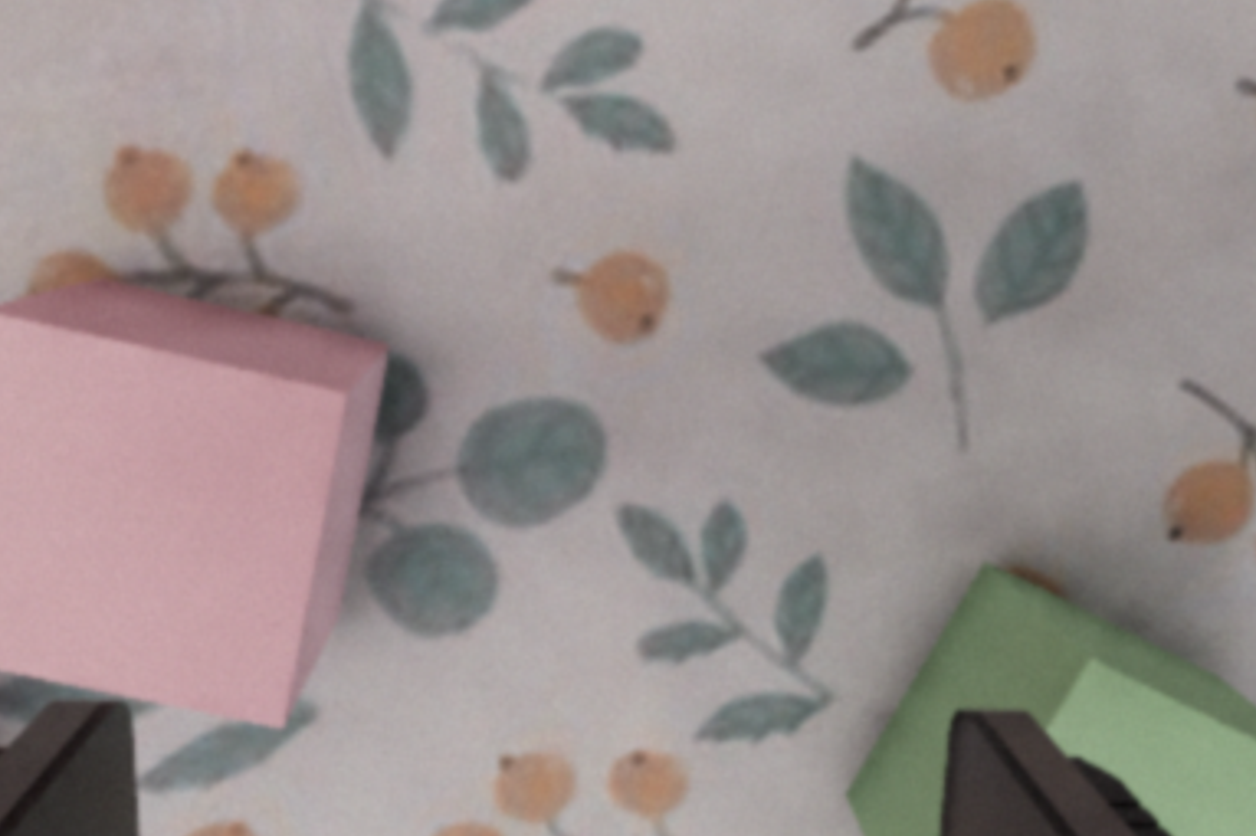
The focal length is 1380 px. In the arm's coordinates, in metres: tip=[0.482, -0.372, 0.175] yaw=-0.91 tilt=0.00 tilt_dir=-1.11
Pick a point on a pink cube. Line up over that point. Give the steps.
Pink cube: pixel (129, 480)
Spot straight below the gripper: (547, 438)
Error right in the image ~ -0.079 m
Error up in the image ~ 0.004 m
Image right, in the arm's axes = (cos(yaw), sin(yaw)) = (cos(-0.91), sin(-0.91)) = (0.614, -0.790)
Image up, in the arm's axes = (-sin(yaw), cos(yaw)) = (0.790, 0.614)
Move = error right * image right + error up * image up = -0.079 * (0.614, -0.790) + 0.004 * (0.790, 0.614) = (-0.045, 0.065) m
New position = tip + move = (0.482, -0.372) + (-0.045, 0.065) = (0.437, -0.307) m
Distance to move = sqrt((-0.045)**2 + 0.065**2) = 0.079 m
Lined up before the move (within 0.02 m)? 0.079 >= 0.02, so no
